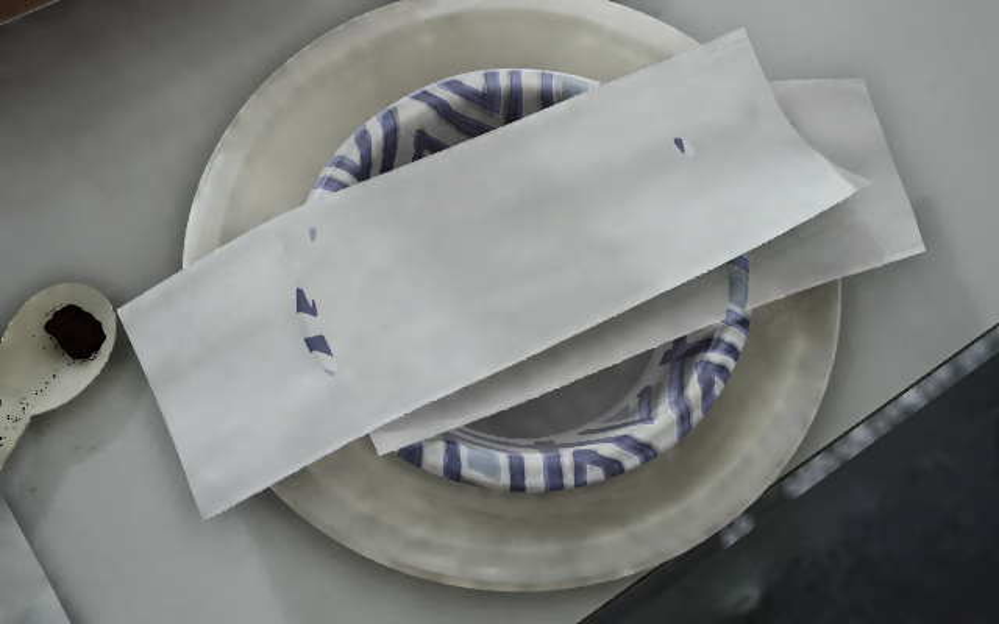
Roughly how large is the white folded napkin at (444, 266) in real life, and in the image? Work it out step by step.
Real size: about 23.0 cm
Edges: (160, 408), (777, 102)
Apparent size = sqrt((777 - 160)^2 + (408 - 102)^2) = 689 px
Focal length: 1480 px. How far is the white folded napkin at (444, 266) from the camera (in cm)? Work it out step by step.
Distance = focal length * real size / apparent size = 1480 * 23.0 / 689 = 49.4 cm
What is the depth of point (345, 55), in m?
0.532
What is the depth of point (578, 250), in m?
0.481
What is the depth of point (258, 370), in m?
0.471
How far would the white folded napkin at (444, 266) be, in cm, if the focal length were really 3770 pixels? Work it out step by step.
Distance = focal length * real size / apparent size = 3770 * 23.0 / 689 = 125.8 cm
